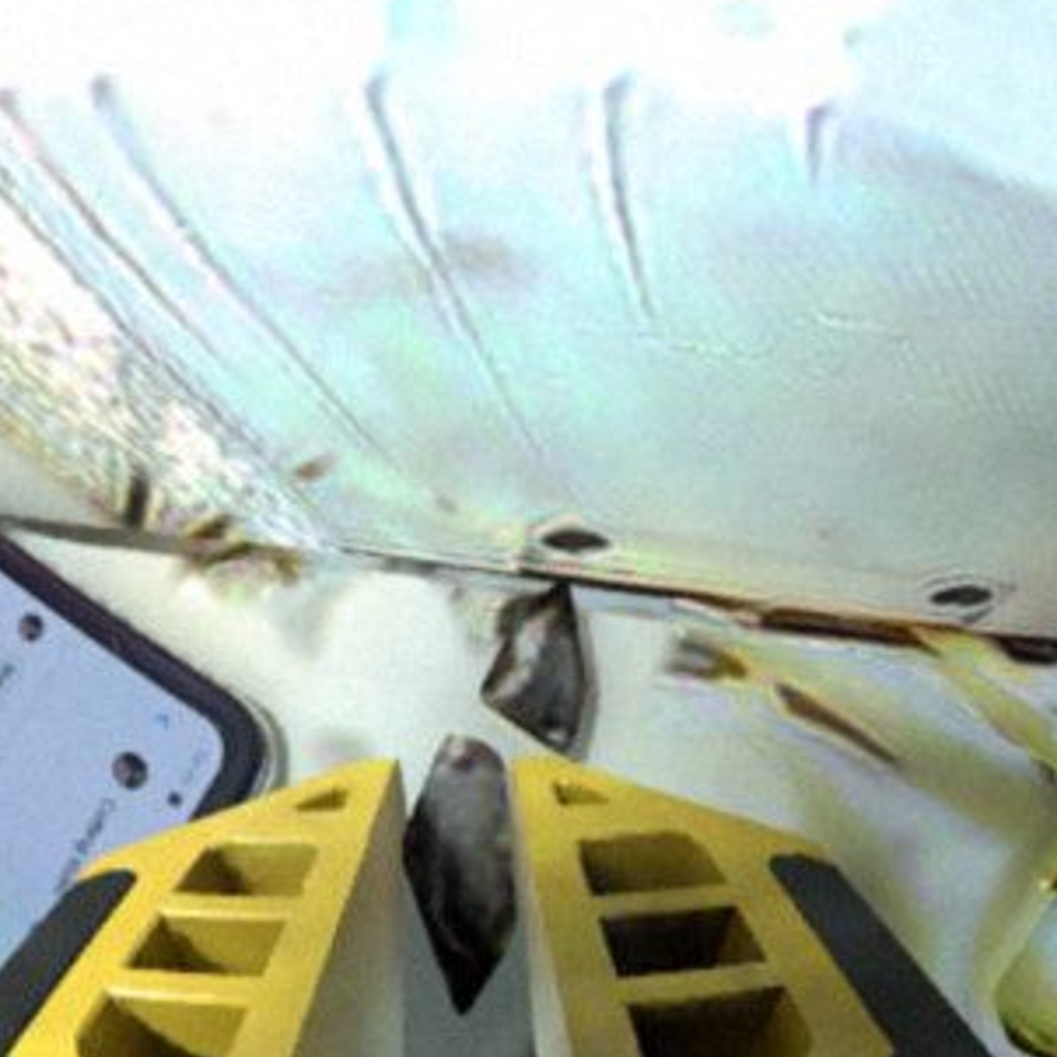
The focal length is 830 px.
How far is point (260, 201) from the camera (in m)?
0.063
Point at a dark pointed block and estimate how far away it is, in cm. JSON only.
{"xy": [470, 824], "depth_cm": 9.3}
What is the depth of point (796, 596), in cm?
11.6
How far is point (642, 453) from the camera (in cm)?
9.0
